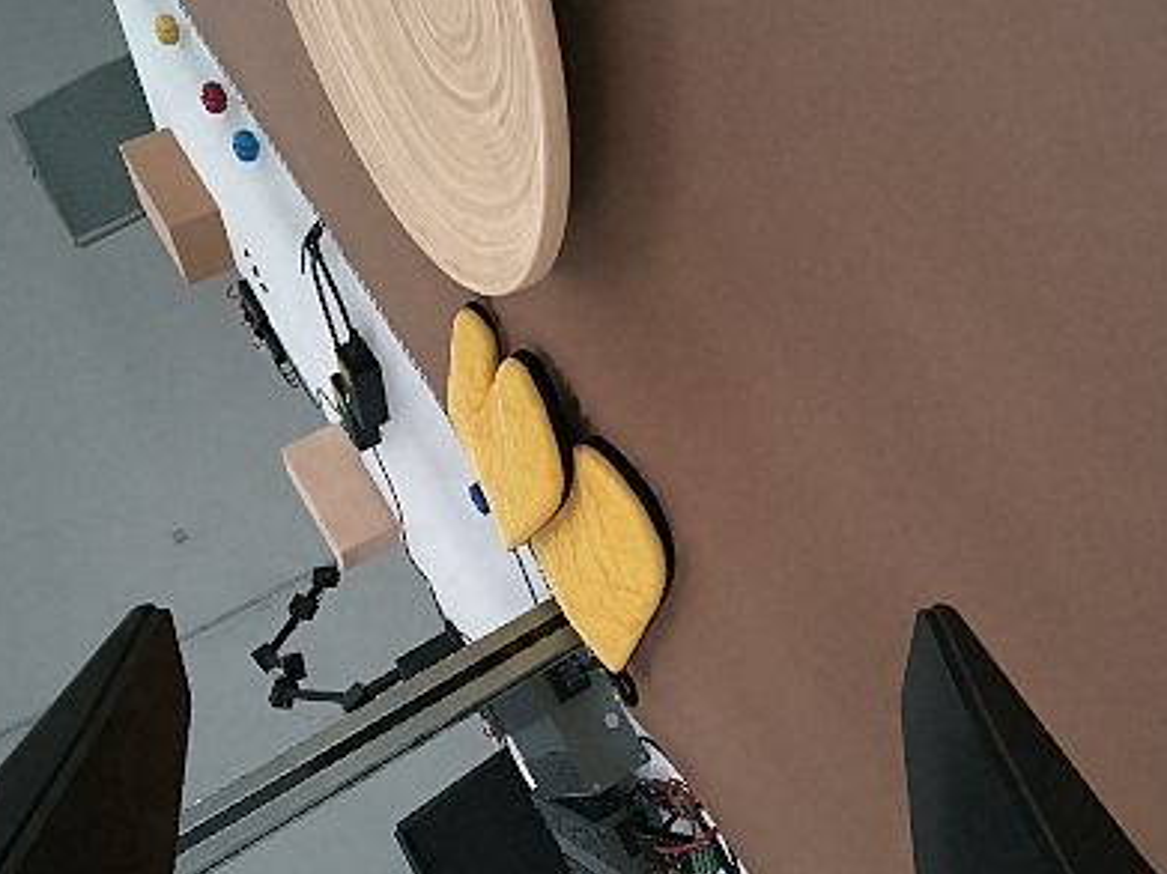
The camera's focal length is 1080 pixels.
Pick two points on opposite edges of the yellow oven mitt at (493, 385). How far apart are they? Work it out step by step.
Actual span ≈ 15.0 cm
Opposite edges: (460, 310), (552, 518)
Apparent span = √((552 - 460)² + (518 - 310)²) = 227 px
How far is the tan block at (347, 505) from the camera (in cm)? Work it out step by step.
Actual span ≈ 19.2 cm
Opposite edges: (308, 435), (375, 555)
Apparent span = √((375 - 308)² + (555 - 435)²) = 137 px
Depth = focal length · actual span / apparent span = 1080 · 19.2 / 137 = 151.4 cm
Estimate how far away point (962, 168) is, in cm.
30.1
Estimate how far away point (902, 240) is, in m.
0.336
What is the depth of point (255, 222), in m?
1.377
